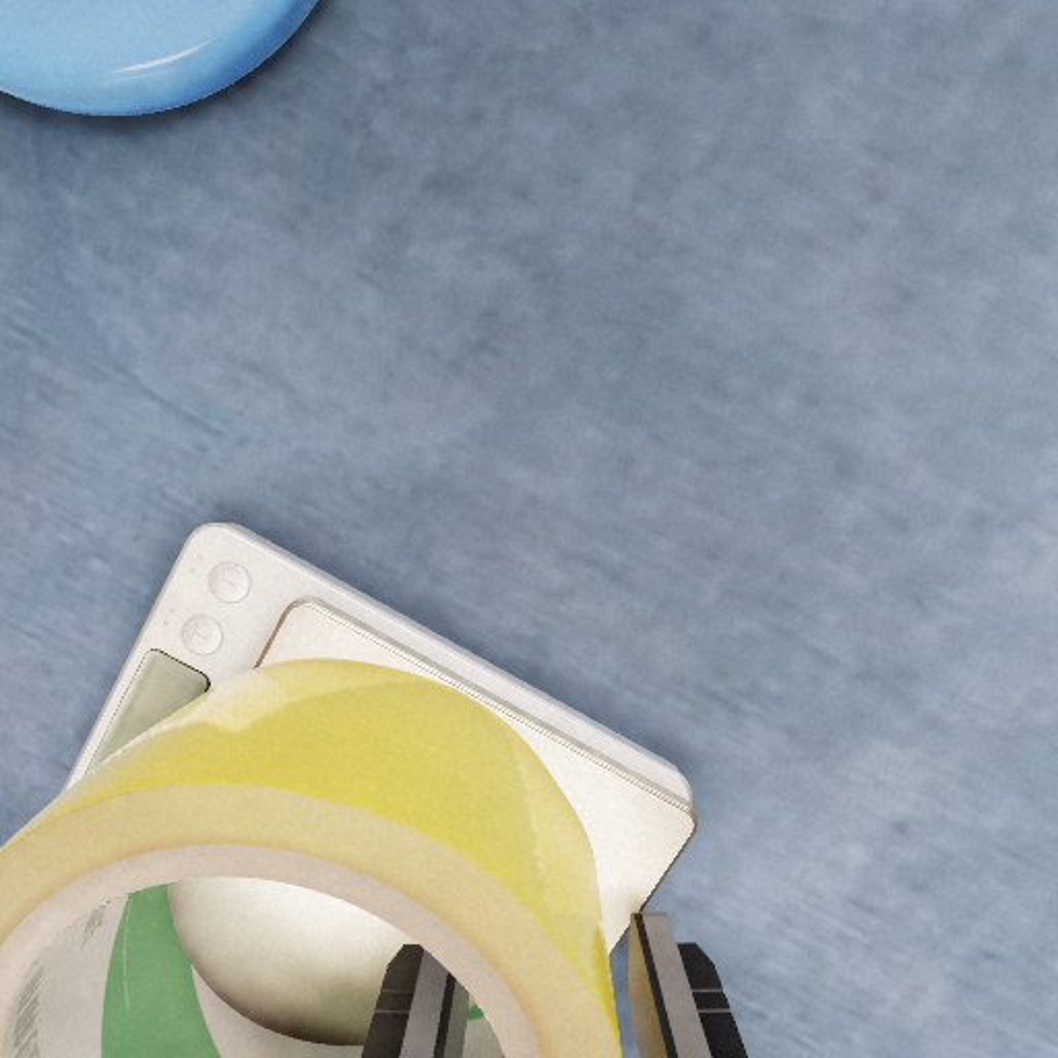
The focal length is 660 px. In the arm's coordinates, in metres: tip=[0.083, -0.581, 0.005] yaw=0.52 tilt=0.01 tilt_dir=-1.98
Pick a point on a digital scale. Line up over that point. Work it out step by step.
Digital scale: at (277, 594)
Where the gripper would land: (548, 911)
Error right in the image ≈ -0.057 m
Error up in the image ≈ 0.069 m
Image right, in the arm's axes = (cos(yaw), sin(yaw)) = (cos(0.52), sin(0.52)) = (0.868, 0.497)
Image up, in the arm's axes = (-sin(yaw), cos(yaw)) = (-0.497, 0.868)
Move = error right × image right + error up × image up = -0.057 × (0.868, 0.497) + 0.069 × (-0.497, 0.868) = (-0.084, 0.032) m
New position = tip + move = (0.083, -0.581) + (-0.084, 0.032) = (-0.001, -0.549) m
Distance to move = √((-0.084)² + 0.032²) = 0.090 m
Already lined up (within 0.02 m)? 0.090 ≥ 0.02, so no
